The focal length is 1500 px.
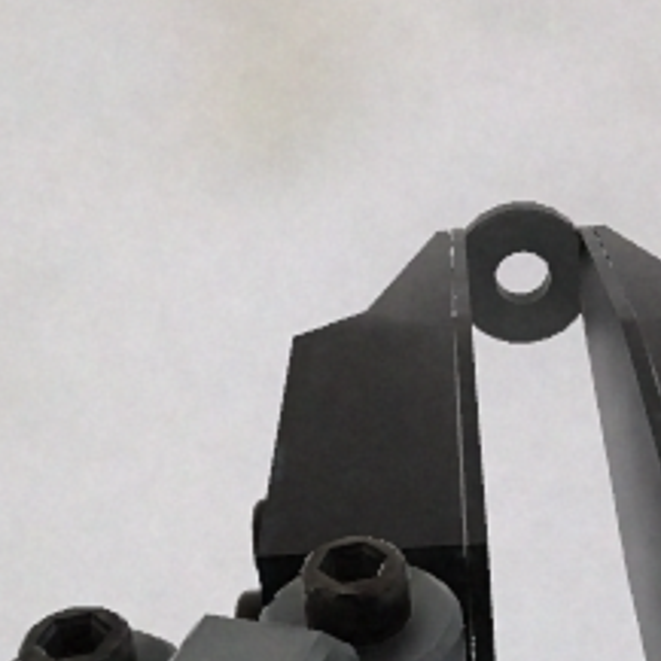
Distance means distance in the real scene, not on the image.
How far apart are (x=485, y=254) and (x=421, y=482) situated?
0.169 ft

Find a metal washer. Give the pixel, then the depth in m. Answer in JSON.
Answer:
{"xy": [543, 223], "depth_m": 0.133}

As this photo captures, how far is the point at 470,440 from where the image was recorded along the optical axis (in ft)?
0.29

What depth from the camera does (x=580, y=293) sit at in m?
0.14

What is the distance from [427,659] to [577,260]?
0.228 feet

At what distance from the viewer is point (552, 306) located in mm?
136

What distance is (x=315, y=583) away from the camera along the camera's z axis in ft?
0.23

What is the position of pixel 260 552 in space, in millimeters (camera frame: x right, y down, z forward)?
(-4, 12, 81)

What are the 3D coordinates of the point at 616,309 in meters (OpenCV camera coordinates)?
(0.020, -0.001, 0.105)

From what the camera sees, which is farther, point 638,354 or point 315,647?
point 638,354

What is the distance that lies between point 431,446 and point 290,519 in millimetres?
10

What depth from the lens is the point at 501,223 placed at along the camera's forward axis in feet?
0.44

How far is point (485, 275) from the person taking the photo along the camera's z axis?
135 millimetres

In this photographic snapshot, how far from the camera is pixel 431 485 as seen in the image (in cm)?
8.5

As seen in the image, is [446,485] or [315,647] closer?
[315,647]

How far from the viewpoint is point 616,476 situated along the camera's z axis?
0.11 metres
